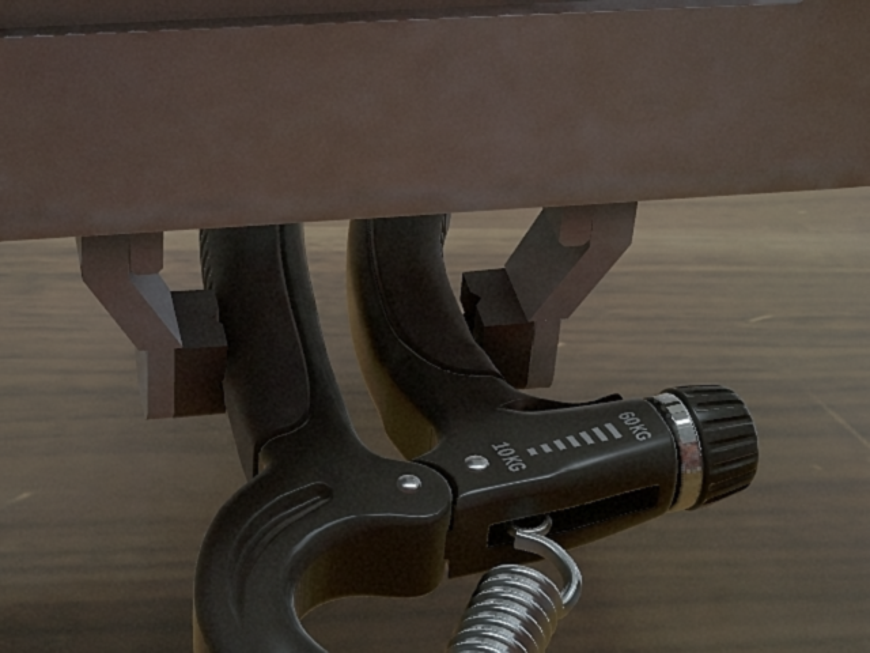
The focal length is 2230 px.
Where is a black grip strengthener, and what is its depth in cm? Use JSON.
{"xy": [341, 524], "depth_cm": 36.1}
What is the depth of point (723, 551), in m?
0.461
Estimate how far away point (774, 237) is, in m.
0.560
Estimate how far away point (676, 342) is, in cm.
52.0
